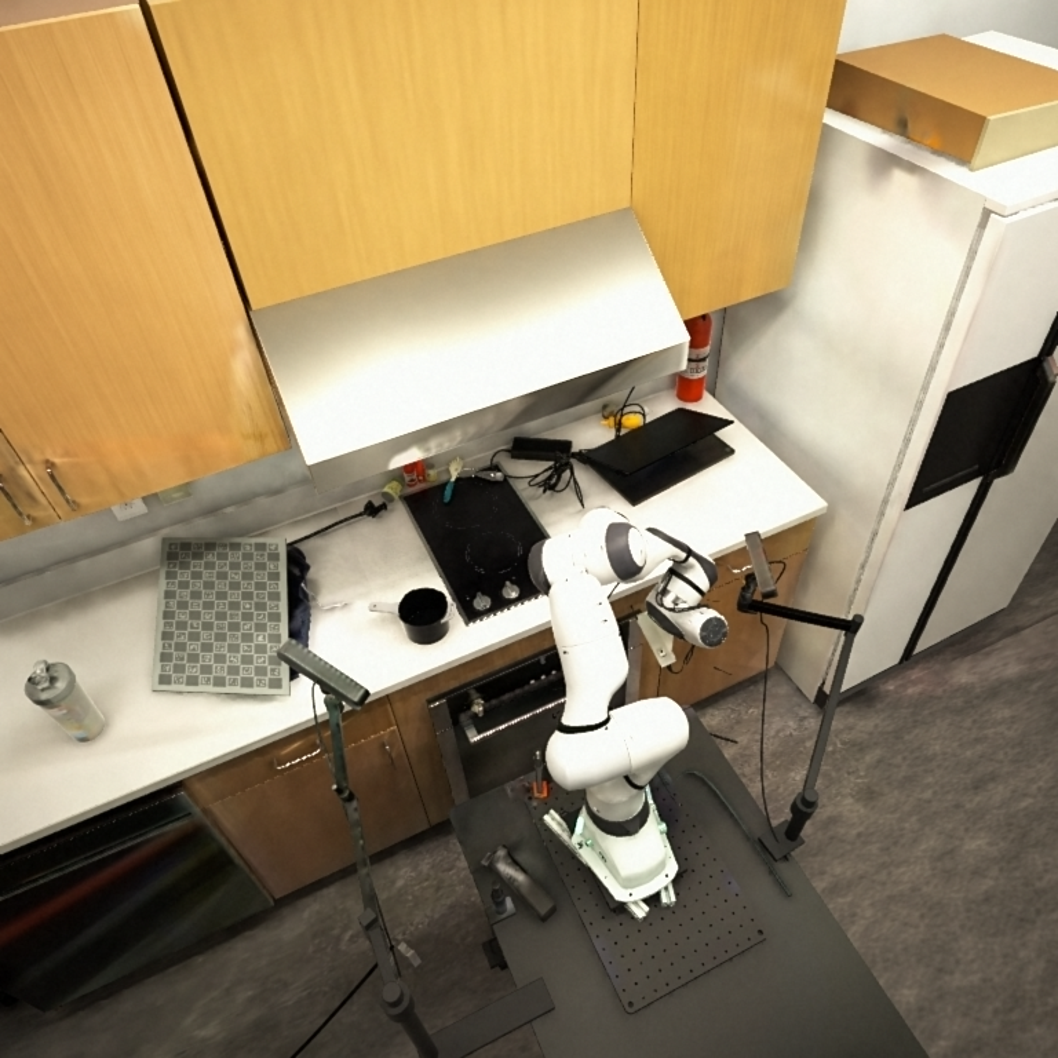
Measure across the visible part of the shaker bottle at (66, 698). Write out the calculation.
Actual span: about 8.4 cm
Edge pixels: (51, 717), (79, 684)
Span in pixels = sqrt((79 - 51)^2 + (717 - 684)^2) = 43 px
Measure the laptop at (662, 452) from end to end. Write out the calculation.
Actual span: about 37.3 cm
Edge pixels: (606, 481), (728, 420)
Span in pixels = sqrt((728 - 606)^2 + (481 - 420)^2) = 136 px
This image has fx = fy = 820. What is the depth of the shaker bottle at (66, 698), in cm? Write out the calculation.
Depth = focal length * actual span / span in pixels = 820 * 8.4 / 43 = 160.2 cm
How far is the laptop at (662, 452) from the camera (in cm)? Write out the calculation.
Depth = focal length * actual span / span in pixels = 820 * 37.3 / 136 = 224.9 cm
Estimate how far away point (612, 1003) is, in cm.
148.3
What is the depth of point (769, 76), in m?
1.55
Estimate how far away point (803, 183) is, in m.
1.76
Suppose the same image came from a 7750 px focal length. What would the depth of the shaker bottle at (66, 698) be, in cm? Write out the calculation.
Depth = focal length * actual span / span in pixels = 7750 * 8.4 / 43 = 1514.0 cm
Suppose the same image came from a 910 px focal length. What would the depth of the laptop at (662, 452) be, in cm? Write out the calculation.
Depth = focal length * actual span / span in pixels = 910 * 37.3 / 136 = 249.6 cm
